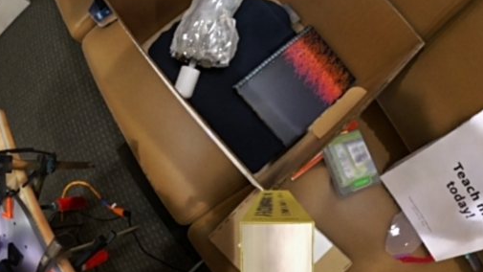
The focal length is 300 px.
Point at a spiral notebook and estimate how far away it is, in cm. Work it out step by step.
Position in the image: (282, 102)
Opposite edges: (270, 54), (322, 113)
Size in pixels = √((322 - 270)² + (113 - 54)²) = 79 px
True size ≈ 15.5 cm
Depth = focal length · true size / size in pixels = 300 · 15.5 / 79 = 58.9 cm
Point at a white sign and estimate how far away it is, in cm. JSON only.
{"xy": [452, 215], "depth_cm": 47.0}
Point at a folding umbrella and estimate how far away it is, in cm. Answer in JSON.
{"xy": [204, 30], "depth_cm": 50.9}
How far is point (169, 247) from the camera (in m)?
1.027
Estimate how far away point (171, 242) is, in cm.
102.9
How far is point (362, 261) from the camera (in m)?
0.542
